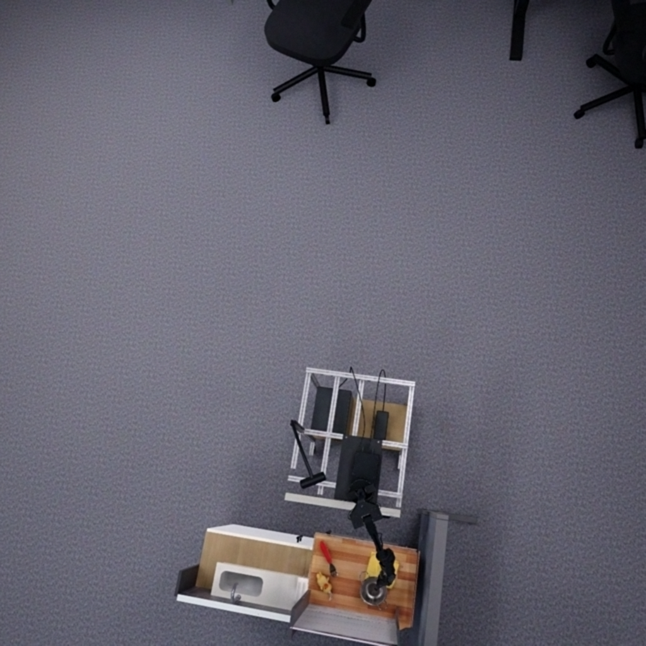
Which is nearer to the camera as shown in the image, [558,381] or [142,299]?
[558,381]

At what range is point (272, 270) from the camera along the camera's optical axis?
329.0cm

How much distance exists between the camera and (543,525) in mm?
2776

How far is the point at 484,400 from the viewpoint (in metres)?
2.970

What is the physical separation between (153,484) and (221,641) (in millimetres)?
815

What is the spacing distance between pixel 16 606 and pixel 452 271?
9.188 feet

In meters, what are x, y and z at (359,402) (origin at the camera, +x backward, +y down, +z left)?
(-2.445, 0.331, -0.154)

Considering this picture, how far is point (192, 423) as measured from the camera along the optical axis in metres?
3.082

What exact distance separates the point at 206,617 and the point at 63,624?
2.341 feet

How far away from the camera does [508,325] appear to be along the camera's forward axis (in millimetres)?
3069

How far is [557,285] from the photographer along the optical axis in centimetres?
310.7

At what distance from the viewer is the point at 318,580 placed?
222.7 centimetres

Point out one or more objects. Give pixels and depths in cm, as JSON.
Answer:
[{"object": "silver metal bowl", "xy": [373, 595], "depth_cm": 218.3}]

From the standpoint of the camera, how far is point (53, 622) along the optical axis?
2.863 m

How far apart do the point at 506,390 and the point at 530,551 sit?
764 mm

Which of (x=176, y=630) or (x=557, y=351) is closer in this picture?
(x=176, y=630)

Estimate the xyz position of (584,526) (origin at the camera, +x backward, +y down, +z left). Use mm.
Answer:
(-2757, 958, -1231)

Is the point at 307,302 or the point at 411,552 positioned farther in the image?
the point at 307,302
